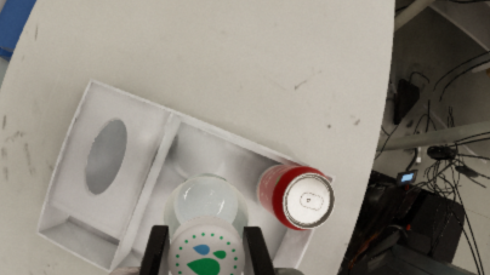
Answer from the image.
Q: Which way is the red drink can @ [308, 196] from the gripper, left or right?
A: Right.
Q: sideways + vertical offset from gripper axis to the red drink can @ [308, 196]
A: 9.7 cm right and 4.6 cm down.
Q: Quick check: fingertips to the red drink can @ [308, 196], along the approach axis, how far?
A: 12.4 cm.
